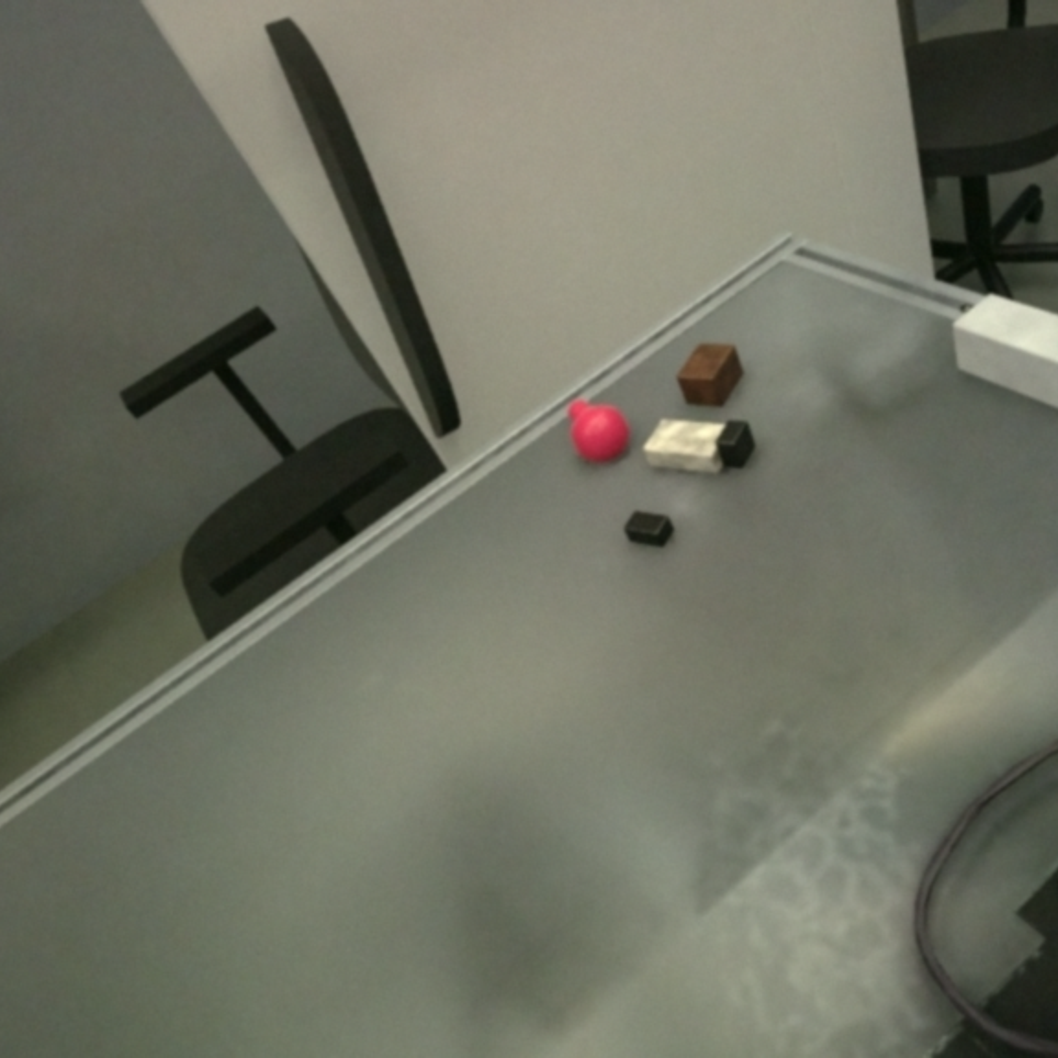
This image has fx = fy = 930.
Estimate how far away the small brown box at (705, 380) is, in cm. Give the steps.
True size ~ 6.3 cm
Endpoints: (691, 403), (729, 345)
Size in pixels = sqrt((729 - 691)**2 + (403 - 345)**2) = 69 px
Depth = focal length * true size / size in pixels = 930 * 6.3 / 69 = 84.9 cm
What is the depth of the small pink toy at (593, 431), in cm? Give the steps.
True size ~ 5.2 cm
Endpoints: (571, 427), (627, 438)
Size in pixels = sqrt((627 - 571)**2 + (438 - 427)**2) = 57 px
Depth = focal length * true size / size in pixels = 930 * 5.2 / 57 = 84.8 cm
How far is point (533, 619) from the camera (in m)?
0.739
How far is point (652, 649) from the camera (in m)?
0.678
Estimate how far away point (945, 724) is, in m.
0.562
